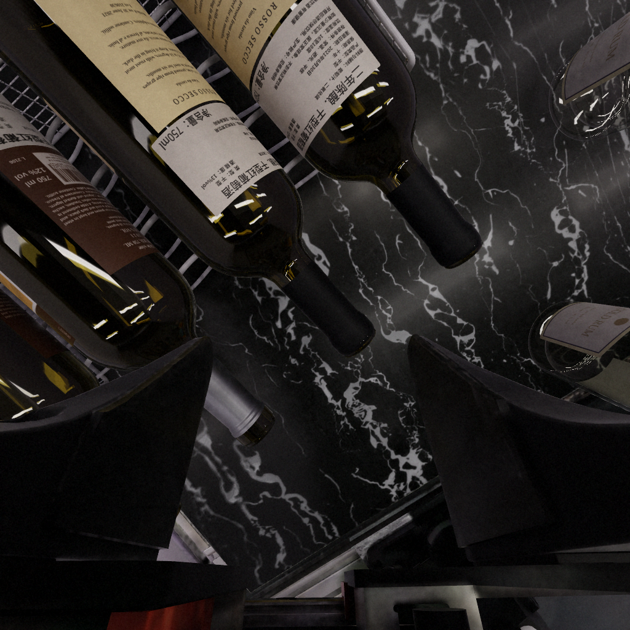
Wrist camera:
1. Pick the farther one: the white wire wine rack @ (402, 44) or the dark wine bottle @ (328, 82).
the white wire wine rack
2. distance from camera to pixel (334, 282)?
37.1cm
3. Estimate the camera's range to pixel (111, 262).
18.6cm
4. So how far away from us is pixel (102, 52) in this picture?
16.3cm
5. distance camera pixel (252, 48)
17.7cm
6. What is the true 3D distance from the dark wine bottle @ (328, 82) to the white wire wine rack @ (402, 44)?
6.5cm
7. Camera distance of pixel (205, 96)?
18.1cm
